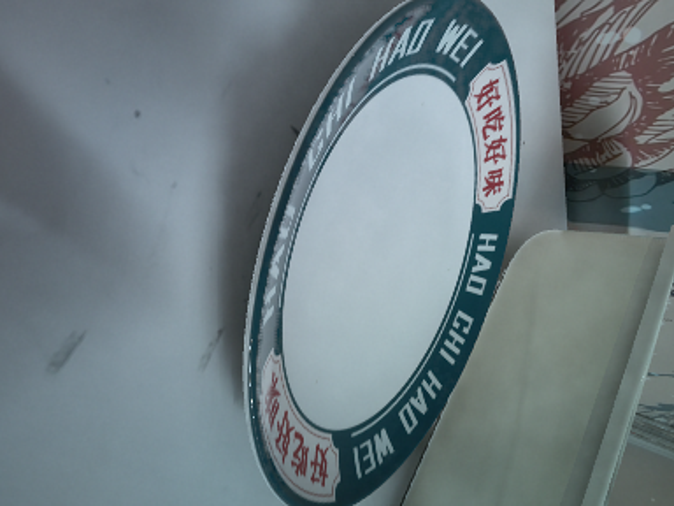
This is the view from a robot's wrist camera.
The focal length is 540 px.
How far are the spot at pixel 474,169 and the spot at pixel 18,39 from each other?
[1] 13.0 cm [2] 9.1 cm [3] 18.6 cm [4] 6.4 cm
3
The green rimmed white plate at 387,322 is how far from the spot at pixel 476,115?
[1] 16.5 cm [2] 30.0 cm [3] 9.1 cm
3
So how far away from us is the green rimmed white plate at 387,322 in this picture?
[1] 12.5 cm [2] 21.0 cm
2
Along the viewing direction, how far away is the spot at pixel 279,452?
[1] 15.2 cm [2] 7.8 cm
1
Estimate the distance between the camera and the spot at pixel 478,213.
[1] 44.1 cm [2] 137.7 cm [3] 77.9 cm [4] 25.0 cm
4
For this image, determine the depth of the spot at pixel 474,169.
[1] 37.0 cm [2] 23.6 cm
2
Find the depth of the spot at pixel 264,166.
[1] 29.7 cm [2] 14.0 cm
2
